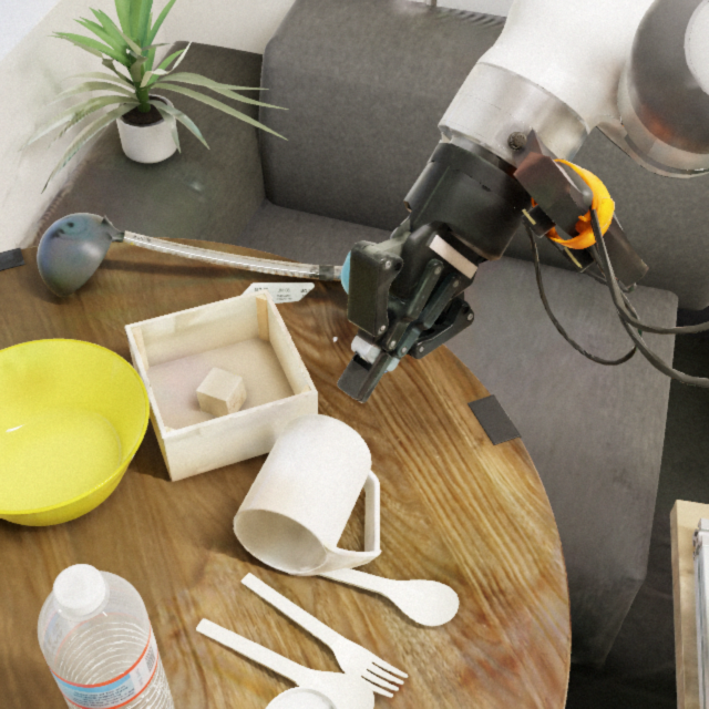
Q1. is the ladle at (68, 248) behind the potted plant at (140, 126) depth-wise
A1. No.

Q2. What distance separates the white pitcher at (297, 470) from the camera? Tell me briefly.
A2. Roughly 74.4 cm.

Q3. Which object lies further away from the lens, the wooden block cube at (224, 397) or pixel (415, 649)? Tell me briefly.
A3. The wooden block cube at (224, 397) is further.

Q4. Which is closer: pixel (258, 412), pixel (658, 310)? Tell me briefly.
A4. Pixel (258, 412), I think.

Q5. Is pixel (257, 396) more distant from the camera than 200 cm?
A5. No.

Q6. Check whether pixel (55, 52) lies at a greater depth than pixel (45, 491).
A6. Yes.

Q7. Work out how far pixel (669, 678) is from the camera's viewpoint. Tell me briefly.
A7. About 179.0 cm from the camera.

